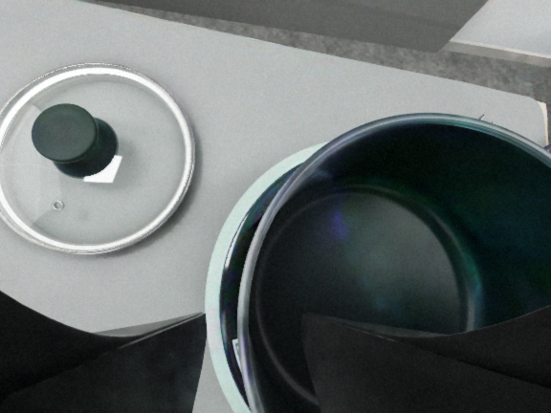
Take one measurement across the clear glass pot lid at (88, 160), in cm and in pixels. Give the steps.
Actual size: about 19.5 cm
Endpoints: (88, 62), (88, 255)
Apparent size = 255 - 62 = 193 px
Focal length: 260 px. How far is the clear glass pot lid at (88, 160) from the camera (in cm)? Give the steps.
Distance = focal length * actual size / apparent size = 260 * 19.5 / 193 = 26.3 cm
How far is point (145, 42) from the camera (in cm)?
30.1
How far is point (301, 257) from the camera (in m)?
0.199
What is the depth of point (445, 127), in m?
0.137
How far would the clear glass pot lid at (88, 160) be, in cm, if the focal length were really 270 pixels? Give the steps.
Distance = focal length * actual size / apparent size = 270 * 19.5 / 193 = 27.3 cm
